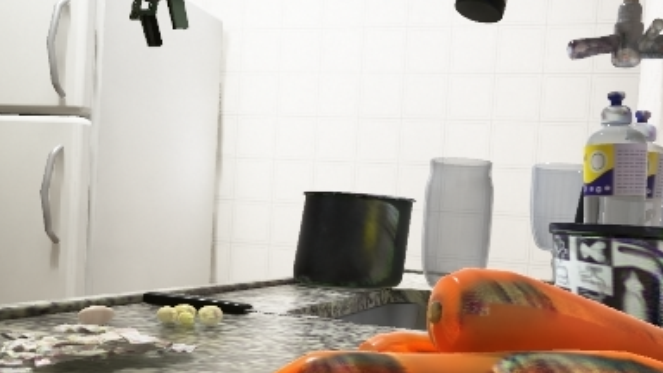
Width of the large black pot at x=339, y=227 please. Answer in centimetres. Something like 14.7 cm.
In this picture, how far from the camera is the clear detergent bottle at x=615, y=170 in centimetres? I'd estimate 64.6 cm.
I need to know which is nearer the camera, the large black pot at x=339, y=227 or the knife at x=230, y=306. The knife.
